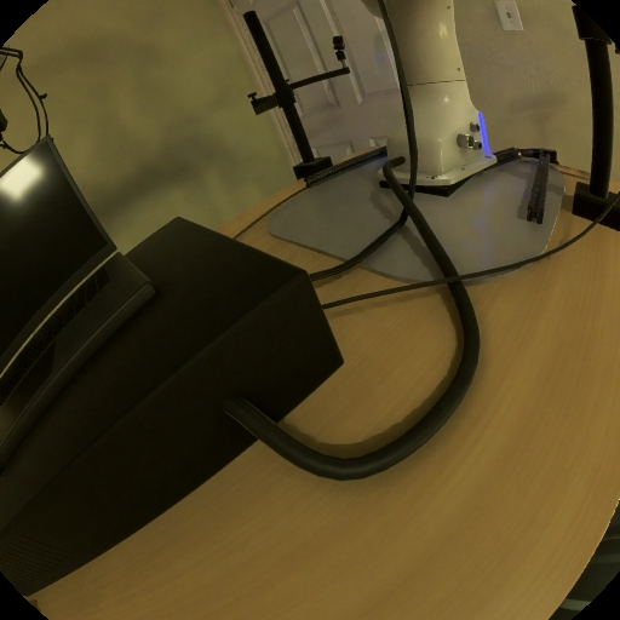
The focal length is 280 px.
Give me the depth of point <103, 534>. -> Estimated at 11.8 cm.
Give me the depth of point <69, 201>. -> Estimated at 27.2 cm.
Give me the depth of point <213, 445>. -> Estimated at 15.4 cm.
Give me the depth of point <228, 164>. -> Estimated at 117.9 cm.
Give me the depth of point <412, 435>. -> Estimated at 13.1 cm.
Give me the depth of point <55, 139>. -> Estimated at 55.1 cm.
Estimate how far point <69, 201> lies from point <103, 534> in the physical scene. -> Roughly 40.3 cm in a straight line.
